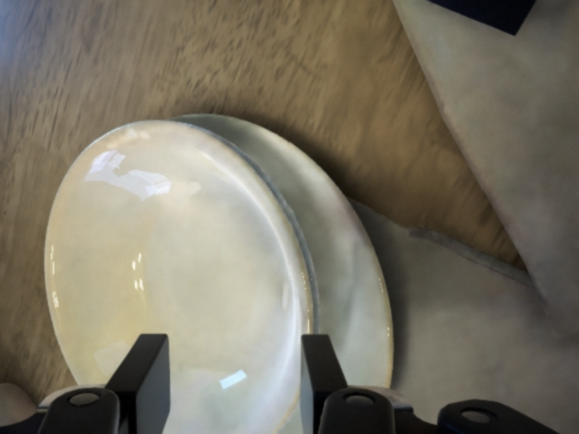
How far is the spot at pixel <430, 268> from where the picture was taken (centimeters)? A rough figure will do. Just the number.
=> 20
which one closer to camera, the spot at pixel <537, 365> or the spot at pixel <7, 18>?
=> spot at pixel <537, 365>
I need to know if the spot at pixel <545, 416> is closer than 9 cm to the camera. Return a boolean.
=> false
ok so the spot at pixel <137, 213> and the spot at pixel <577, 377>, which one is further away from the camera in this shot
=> spot at pixel <137, 213>
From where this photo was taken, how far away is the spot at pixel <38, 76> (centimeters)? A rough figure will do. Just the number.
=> 30
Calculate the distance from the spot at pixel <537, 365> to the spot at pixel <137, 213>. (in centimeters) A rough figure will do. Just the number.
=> 17
